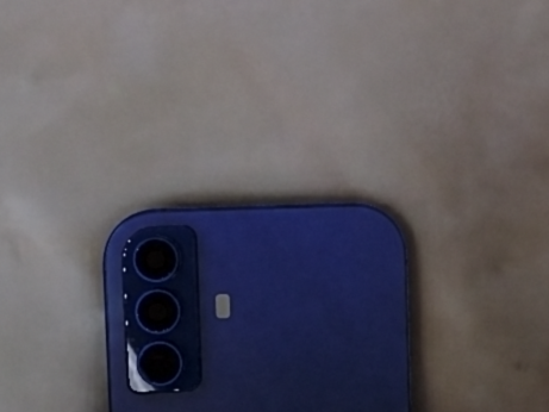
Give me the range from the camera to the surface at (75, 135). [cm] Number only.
9.3
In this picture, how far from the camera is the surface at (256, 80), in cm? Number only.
9.4
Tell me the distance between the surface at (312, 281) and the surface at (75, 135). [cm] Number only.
6.9
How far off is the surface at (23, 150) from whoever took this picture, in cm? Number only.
9.3
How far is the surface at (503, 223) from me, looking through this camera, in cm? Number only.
9.2
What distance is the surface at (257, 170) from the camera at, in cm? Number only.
9.3
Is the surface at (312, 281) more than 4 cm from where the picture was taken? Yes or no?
Yes.
